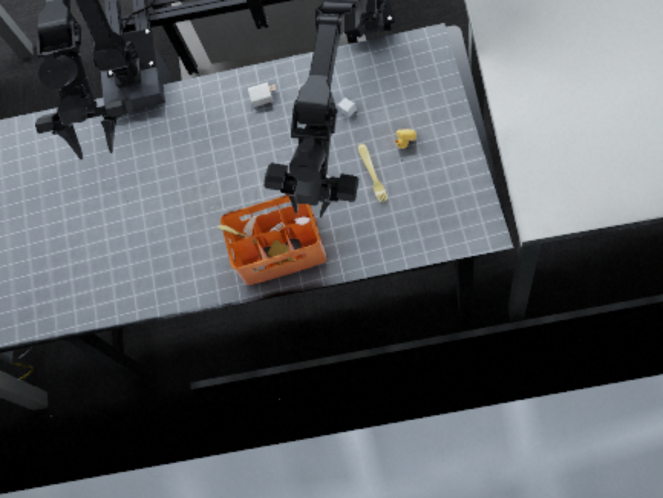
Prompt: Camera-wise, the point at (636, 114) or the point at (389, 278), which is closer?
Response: The point at (636, 114).

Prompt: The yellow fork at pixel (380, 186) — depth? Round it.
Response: Approximately 2.1 m.

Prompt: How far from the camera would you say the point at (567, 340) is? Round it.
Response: Approximately 2.7 m.

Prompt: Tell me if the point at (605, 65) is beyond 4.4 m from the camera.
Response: No.

